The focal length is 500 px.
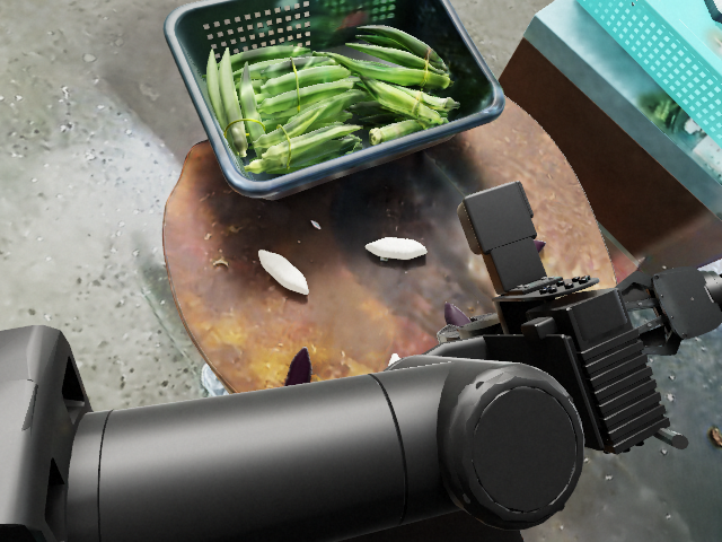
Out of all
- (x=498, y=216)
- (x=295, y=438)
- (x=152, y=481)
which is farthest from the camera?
(x=498, y=216)

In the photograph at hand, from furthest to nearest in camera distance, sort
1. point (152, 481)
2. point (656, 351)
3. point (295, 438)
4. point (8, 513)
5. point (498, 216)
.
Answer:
point (656, 351) → point (498, 216) → point (295, 438) → point (152, 481) → point (8, 513)

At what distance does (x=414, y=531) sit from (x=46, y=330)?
3.214 ft

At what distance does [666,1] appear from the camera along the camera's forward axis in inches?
29.24

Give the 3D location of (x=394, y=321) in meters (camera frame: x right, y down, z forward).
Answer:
(0.039, 0.059, 0.590)

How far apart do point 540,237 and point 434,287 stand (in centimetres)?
16.5

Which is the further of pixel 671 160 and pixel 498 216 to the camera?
pixel 671 160

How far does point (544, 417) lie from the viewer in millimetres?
228

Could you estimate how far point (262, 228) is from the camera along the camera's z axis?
0.604 m

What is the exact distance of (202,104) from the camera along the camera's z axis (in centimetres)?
54.4

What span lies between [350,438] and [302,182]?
36.5 cm

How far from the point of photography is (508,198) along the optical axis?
1.180 feet

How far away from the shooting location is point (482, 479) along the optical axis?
21.6 cm

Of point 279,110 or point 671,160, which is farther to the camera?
point 671,160

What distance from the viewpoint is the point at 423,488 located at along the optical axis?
0.735ft

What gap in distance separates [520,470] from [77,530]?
17.8 centimetres

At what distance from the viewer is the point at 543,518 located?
0.224m

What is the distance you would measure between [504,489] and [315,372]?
35.8 cm

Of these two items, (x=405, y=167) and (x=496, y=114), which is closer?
(x=496, y=114)

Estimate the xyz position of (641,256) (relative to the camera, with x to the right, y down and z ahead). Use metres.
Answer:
(0.458, -0.023, 0.818)

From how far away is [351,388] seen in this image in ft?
0.784

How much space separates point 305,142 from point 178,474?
41.8 cm

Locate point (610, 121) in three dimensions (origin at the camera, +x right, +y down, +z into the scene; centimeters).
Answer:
(35.5, -21.2, 71.1)
